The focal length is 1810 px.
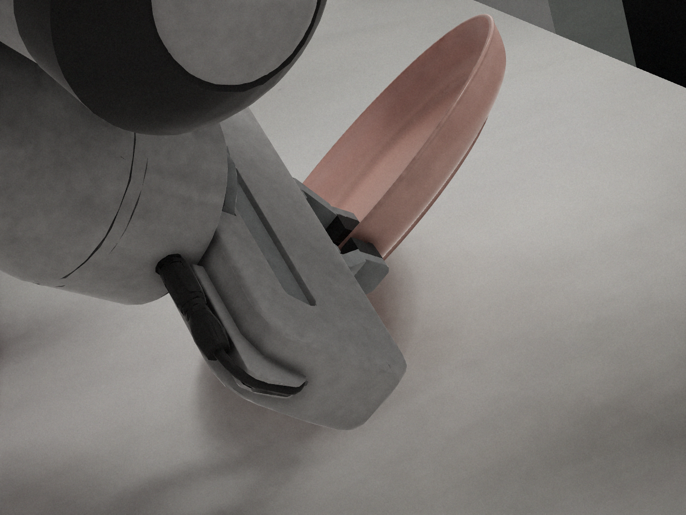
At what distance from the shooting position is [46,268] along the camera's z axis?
649mm

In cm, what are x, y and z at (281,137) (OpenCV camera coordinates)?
(-3.9, -7.5, 113.3)

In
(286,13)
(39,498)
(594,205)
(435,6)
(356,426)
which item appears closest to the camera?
(286,13)

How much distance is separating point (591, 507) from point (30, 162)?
0.846 feet

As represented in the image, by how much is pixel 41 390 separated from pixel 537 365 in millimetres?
265

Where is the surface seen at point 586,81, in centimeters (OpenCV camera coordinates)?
(14.5, -10.5, 107.9)

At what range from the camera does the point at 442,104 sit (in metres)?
0.91

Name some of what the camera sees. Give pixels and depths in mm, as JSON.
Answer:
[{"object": "pink plate", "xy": [447, 98], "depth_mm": 913}]

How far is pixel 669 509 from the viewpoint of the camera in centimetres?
69.1

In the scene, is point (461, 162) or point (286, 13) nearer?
point (286, 13)

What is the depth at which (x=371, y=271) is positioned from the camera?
0.77m

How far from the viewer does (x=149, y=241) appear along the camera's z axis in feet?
2.15

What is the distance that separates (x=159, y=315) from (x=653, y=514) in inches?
13.79

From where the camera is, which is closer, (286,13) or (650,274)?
(286,13)

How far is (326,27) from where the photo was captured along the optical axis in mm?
1295

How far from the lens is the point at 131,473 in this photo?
0.82m

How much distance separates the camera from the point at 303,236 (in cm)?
71.7

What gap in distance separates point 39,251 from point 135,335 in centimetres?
30.6
